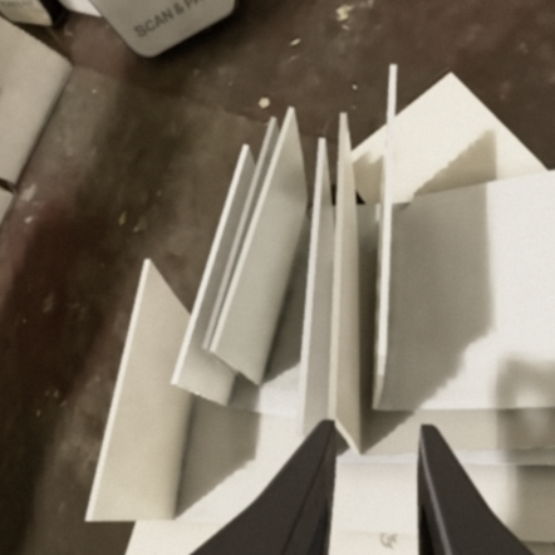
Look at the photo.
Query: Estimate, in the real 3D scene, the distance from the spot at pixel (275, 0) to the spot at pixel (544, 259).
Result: 0.279 metres
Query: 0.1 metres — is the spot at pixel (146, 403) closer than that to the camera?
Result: no
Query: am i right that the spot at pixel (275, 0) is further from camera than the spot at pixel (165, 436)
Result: yes
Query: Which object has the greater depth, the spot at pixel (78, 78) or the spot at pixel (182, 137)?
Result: the spot at pixel (78, 78)
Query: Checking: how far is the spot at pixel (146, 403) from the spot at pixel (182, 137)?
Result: 0.223 metres
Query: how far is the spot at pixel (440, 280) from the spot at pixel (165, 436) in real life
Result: 0.150 metres
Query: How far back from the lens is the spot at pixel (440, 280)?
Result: 0.219 metres
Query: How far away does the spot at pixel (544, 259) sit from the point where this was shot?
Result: 0.196 metres
